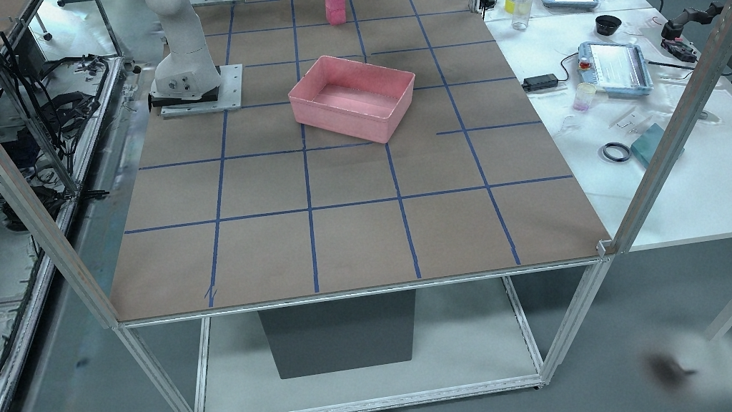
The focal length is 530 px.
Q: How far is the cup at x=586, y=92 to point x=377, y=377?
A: 1.17 metres
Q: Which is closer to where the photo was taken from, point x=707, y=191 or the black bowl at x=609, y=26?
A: Point x=707, y=191
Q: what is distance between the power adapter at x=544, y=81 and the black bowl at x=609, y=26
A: 0.53 metres
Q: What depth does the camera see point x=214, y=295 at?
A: 1.22 metres
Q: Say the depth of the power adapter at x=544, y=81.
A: 1.84 metres
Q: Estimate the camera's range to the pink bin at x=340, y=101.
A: 1.70 metres
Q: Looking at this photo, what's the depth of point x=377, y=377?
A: 1.82 metres
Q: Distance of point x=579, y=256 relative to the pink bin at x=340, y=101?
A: 0.86 metres
